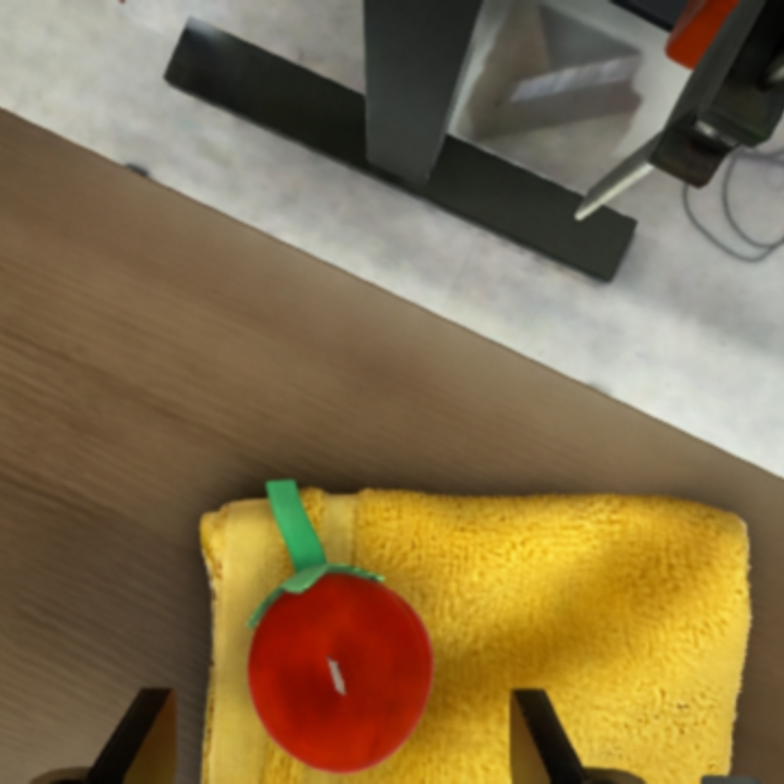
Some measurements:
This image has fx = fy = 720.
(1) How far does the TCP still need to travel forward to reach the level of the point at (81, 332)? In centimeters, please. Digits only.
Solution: 7.6
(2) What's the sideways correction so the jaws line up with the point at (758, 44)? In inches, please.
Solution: 4.6 to the right
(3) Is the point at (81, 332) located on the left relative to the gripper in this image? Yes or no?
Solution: yes
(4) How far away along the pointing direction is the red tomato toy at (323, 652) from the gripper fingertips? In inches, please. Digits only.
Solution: 0.4
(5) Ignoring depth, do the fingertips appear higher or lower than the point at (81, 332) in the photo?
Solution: lower
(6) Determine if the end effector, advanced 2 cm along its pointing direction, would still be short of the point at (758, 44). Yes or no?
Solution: yes
